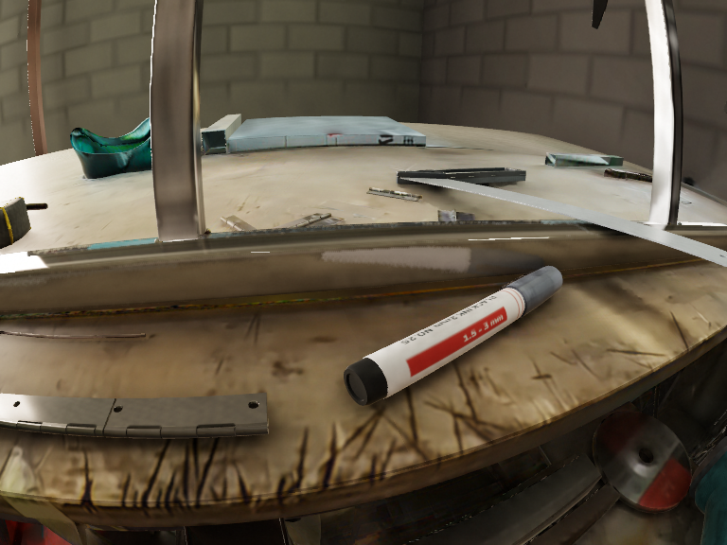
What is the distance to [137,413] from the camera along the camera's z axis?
104 millimetres

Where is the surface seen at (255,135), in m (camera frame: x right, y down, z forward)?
(-0.199, -0.252, 0.637)

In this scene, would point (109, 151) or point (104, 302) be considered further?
point (109, 151)

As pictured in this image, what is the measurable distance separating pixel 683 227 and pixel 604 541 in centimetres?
26.6

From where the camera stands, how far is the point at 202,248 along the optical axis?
0.531 ft

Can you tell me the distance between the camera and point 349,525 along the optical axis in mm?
415

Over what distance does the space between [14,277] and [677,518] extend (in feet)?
1.45

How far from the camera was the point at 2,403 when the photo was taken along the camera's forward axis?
91 mm

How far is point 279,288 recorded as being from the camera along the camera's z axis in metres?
0.17

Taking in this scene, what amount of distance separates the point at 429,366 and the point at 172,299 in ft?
0.39

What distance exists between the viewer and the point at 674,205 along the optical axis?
0.852ft

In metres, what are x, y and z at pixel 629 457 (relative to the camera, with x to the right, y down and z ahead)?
(0.203, 0.142, 0.211)

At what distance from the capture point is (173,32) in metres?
0.15

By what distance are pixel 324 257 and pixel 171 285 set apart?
7.2cm

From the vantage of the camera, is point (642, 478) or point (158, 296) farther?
point (642, 478)

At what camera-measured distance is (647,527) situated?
0.16 metres

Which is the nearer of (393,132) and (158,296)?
(158,296)
